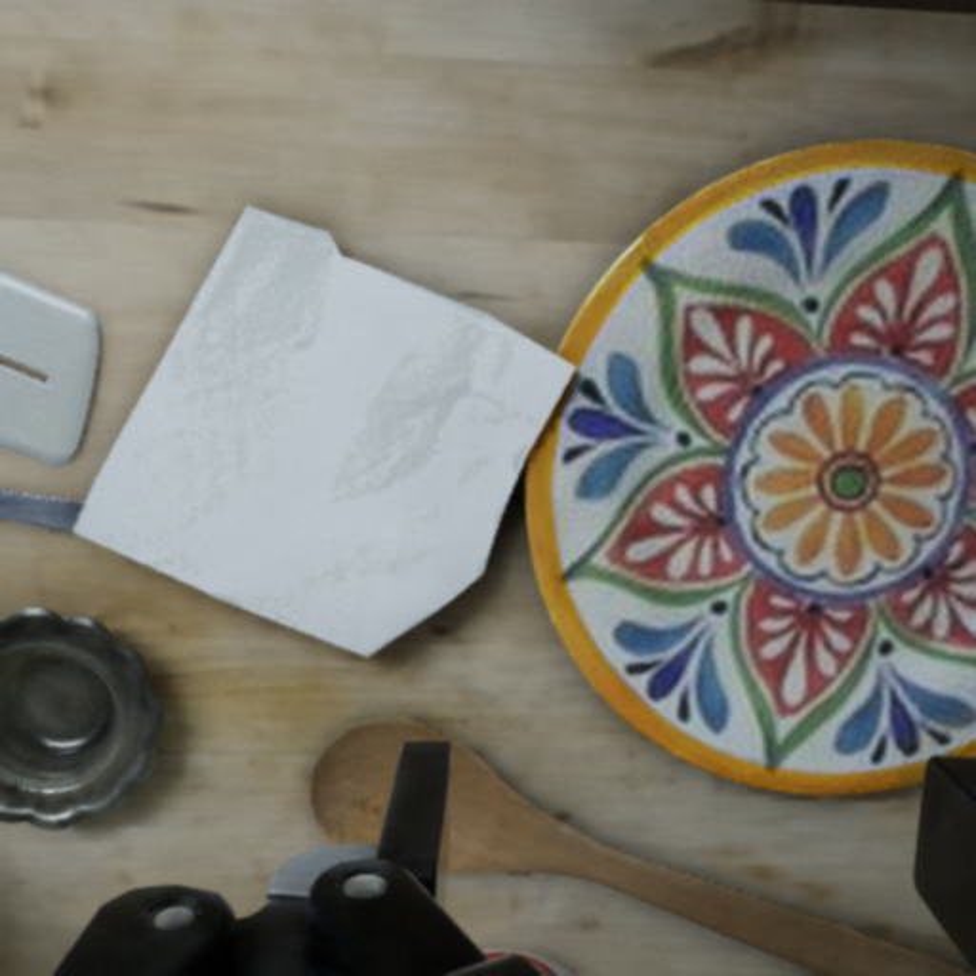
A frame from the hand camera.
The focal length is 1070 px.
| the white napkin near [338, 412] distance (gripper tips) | 274 millimeters |
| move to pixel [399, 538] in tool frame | left: 64 millimeters / down: 21 millimeters / forward: 254 millimeters |
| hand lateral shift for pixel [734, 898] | right: 80 millimeters |
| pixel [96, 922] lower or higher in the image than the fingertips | lower |
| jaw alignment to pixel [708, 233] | right: 55 millimeters / up: 95 millimeters |
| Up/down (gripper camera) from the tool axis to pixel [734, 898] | down |
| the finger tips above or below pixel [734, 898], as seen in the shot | above |
